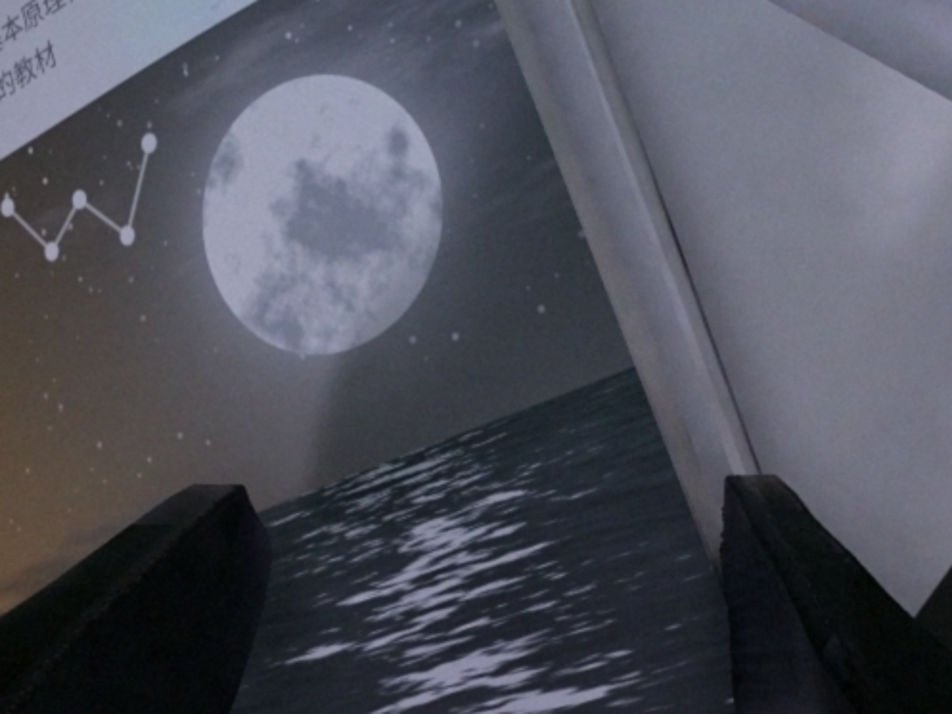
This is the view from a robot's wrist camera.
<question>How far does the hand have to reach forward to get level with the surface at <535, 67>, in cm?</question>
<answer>2.9 centimeters</answer>
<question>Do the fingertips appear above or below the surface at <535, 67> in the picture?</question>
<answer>below</answer>
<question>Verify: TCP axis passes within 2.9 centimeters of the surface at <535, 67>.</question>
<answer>no</answer>
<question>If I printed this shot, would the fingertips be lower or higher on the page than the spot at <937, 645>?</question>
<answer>higher</answer>
